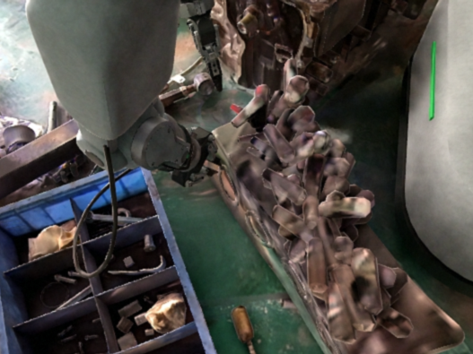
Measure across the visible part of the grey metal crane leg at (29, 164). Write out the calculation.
Actual span: about 6.8 cm
Edge pixels: (20, 147), (37, 178)
Apparent span = sqrt((37 - 20)^2 + (178 - 147)^2) = 35 px
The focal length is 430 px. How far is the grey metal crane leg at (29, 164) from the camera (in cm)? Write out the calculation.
Distance = focal length * actual span / apparent span = 430 * 6.8 / 35 = 83.5 cm
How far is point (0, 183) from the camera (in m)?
0.839
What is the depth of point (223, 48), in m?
0.934
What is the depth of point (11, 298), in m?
0.748
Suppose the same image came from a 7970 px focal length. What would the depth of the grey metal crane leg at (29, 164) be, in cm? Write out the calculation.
Distance = focal length * actual span / apparent span = 7970 * 6.8 / 35 = 1548.5 cm
